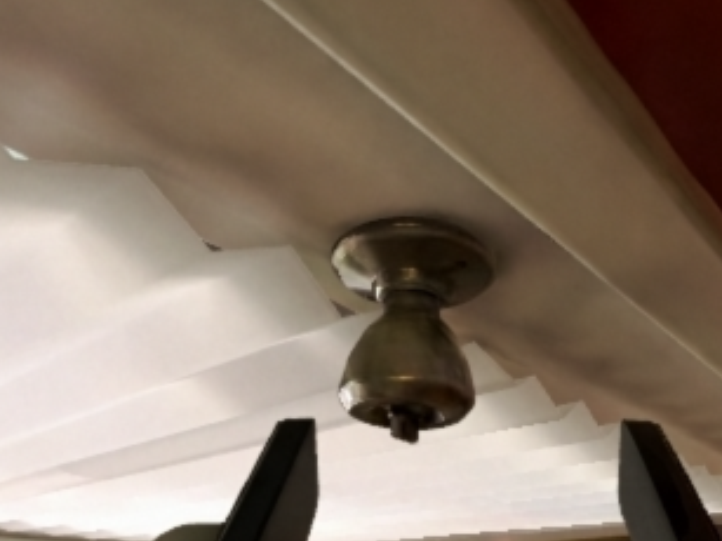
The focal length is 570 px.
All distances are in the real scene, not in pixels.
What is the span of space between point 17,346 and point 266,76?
0.643ft

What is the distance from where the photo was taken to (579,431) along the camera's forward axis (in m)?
0.353

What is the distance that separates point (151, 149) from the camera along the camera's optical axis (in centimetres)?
18.6

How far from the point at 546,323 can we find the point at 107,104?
0.204 m

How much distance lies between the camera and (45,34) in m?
0.149

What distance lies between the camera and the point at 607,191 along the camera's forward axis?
5.38 inches

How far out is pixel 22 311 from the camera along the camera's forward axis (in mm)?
266

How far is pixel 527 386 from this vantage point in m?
0.315

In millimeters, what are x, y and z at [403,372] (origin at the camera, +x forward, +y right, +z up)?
(188, 16, -30)

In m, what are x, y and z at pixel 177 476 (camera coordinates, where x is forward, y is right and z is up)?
(0.557, -0.141, -0.162)

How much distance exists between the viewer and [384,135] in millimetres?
168

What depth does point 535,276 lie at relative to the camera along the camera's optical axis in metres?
0.234

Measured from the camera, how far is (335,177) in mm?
189

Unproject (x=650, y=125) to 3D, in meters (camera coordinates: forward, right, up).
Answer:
(0.131, 0.075, 0.037)
